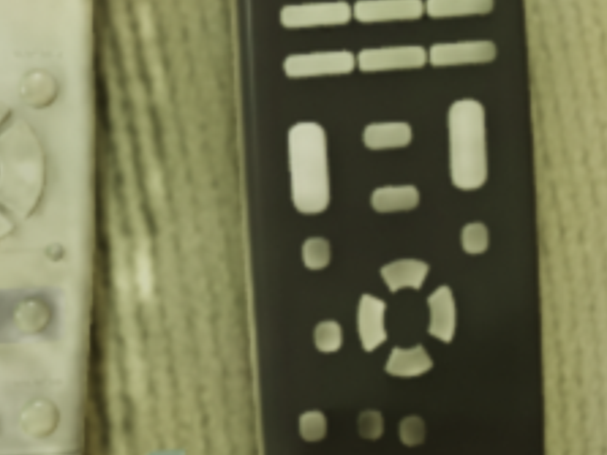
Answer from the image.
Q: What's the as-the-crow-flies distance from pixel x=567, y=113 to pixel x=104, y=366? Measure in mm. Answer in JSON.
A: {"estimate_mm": 114}
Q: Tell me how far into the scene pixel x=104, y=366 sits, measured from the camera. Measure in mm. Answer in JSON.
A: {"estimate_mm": 198}
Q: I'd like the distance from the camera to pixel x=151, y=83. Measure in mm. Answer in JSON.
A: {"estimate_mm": 193}
